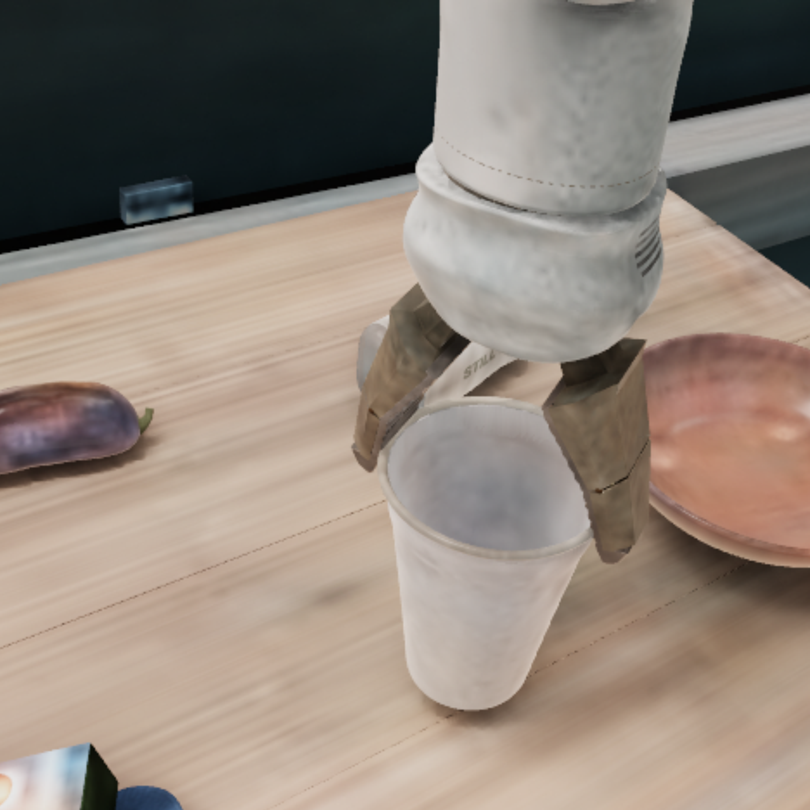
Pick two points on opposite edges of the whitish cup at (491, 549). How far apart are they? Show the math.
Actual size ~ 14.6 cm
Endpoints: (468, 396), (514, 693)
Size in pixels = sqrt((514 - 468)**2 + (693 - 396)**2) = 301 px
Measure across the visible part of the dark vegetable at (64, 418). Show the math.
Actual size ~ 4.5 cm
Endpoints: (58, 380), (72, 460)
Size in pixels = sqrt((72 - 58)**2 + (460 - 380)**2) = 81 px
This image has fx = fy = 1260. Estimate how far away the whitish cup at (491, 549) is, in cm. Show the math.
Distance = focal length * actual size / size in pixels = 1260 * 14.6 / 301 = 61.1 cm
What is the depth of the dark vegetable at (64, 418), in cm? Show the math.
Distance = focal length * actual size / size in pixels = 1260 * 4.5 / 81 = 70.0 cm
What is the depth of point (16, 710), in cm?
58.8
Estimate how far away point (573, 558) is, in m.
0.54
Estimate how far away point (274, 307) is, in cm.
87.2
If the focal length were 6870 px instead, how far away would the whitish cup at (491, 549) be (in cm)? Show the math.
Distance = focal length * actual size / size in pixels = 6870 * 14.6 / 301 = 333.2 cm
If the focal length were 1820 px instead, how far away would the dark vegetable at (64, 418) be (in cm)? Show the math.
Distance = focal length * actual size / size in pixels = 1820 * 4.5 / 81 = 101.1 cm
